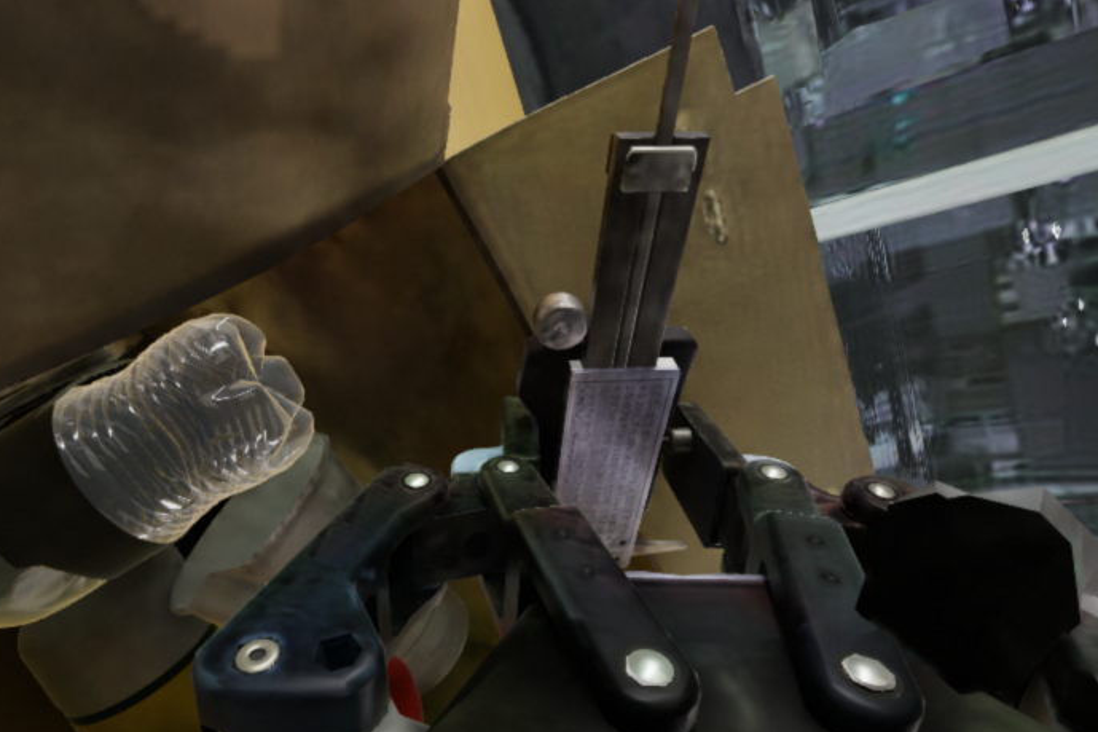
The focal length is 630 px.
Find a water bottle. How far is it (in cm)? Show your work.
Position in the image: (158, 440)
Edges: (28, 414), (129, 569)
Size in pixels = √((129 - 28)² + (569 - 414)²) = 185 px
True size ≈ 6.1 cm
Depth = focal length · true size / size in pixels = 630 · 6.1 / 185 = 20.8 cm
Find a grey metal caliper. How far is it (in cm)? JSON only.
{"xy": [630, 397], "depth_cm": 13.9}
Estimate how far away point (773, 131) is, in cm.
17.8
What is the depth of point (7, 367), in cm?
9.0
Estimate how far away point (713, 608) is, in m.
0.093
